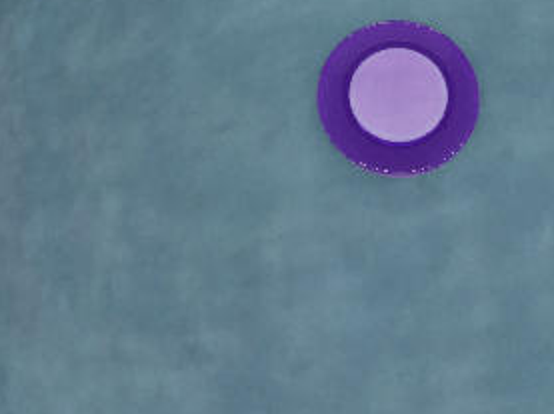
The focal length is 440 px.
**Please verify whether the lens is less than 0.05 m from the purple disc located at (423, 93).**
nope

**What distance is the surface at (139, 373) from the camera at? (Unit: m)**
~0.094 m

**depth from camera for the surface at (47, 213)
(Unit: m)**
~0.102 m

**What's the depth of the surface at (33, 299) in this frame? (Unit: m)**
~0.103 m

**What's the as-the-crow-flies distance from the surface at (237, 307) to the surface at (47, 213)? (Unit: m)**
~0.056 m

**How distant is the purple disc located at (423, 93) from the surface at (467, 331)? (Unit: m)**
~0.045 m

